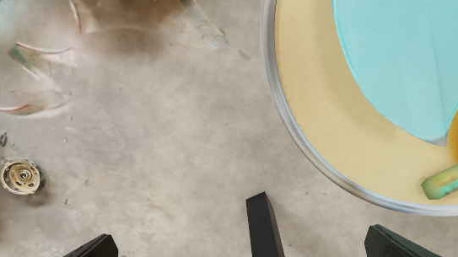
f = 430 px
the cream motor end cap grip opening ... 3.5 inches
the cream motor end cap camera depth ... 39.9 inches
